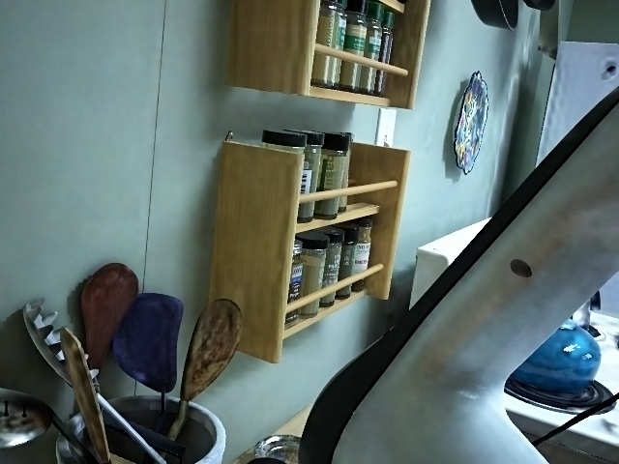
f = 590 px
The distance from the spot at pixel <209, 56> to the reddish-brown spoon seen at <115, 297> is 25.5 cm.
In the real scene, the slotted spoon seen at <18, 411> and the dark blue utensil seen at <156, 343> are separated by 16.7 cm, point to point.
The spot at pixel <76, 60> is at a depth of 46.9 cm.
The camera sees the wooden spoon seen at <206, 339> at a depth of 57.7 cm.
The distance between the lens and the spot at pixel <489, 148> is 171.5 cm.
The camera is separated from the dark blue utensil seen at <156, 343> by 57.2 cm.
